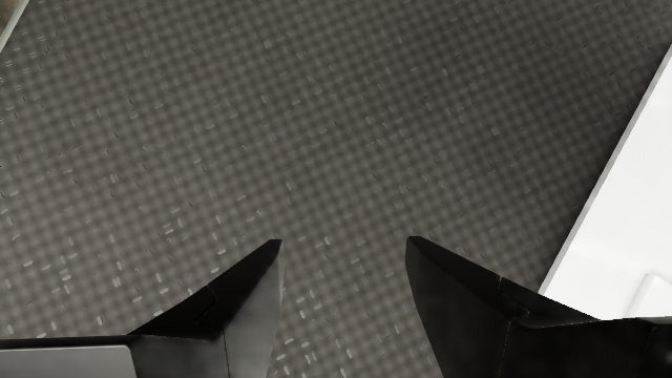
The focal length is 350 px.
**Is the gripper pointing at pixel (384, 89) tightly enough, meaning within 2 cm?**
No

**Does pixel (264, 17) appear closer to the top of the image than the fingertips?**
Yes

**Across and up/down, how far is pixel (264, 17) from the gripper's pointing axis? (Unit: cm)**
left 4.3, up 8.7

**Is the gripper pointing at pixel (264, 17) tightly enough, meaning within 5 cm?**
No

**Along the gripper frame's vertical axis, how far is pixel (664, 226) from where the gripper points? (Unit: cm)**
down 4.2

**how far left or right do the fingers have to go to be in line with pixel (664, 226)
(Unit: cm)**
right 21.6

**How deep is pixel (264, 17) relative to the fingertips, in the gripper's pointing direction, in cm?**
16.7

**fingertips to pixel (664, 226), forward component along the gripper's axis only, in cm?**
9.6

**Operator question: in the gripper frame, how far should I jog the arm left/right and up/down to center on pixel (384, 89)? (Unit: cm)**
right 3.8, up 4.1

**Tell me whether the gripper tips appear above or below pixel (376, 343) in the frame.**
Above

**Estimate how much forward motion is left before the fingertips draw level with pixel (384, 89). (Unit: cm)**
14.4

